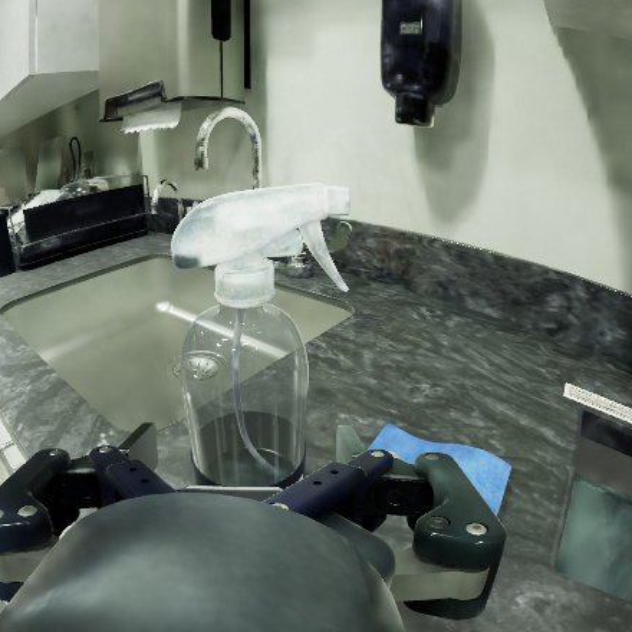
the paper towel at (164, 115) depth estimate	699 mm
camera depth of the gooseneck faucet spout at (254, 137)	684 mm
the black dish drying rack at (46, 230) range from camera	805 mm
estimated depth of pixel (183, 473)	293 mm
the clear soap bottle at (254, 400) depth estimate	198 mm
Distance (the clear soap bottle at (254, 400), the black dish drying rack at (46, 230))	889 mm
